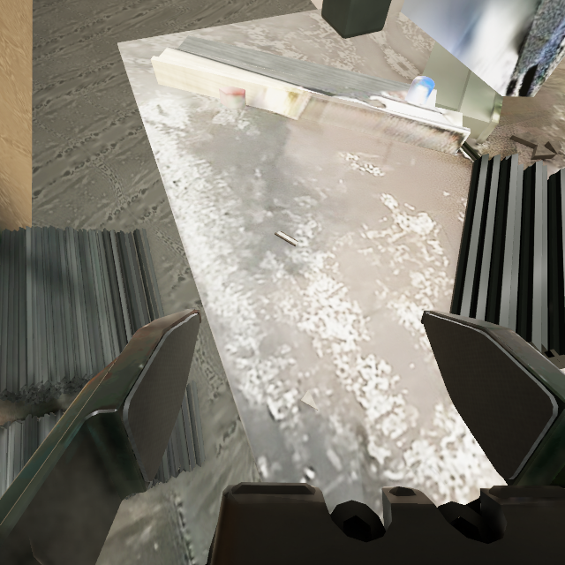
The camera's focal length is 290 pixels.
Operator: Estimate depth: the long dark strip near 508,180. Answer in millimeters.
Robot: About 323 millimeters.
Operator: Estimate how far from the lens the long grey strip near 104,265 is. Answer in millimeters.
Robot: About 1045 millimeters.
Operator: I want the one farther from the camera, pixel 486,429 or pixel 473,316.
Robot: Pixel 473,316.
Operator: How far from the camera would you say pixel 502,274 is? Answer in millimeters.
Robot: About 268 millimeters.
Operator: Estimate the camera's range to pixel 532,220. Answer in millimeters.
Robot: About 299 millimeters.
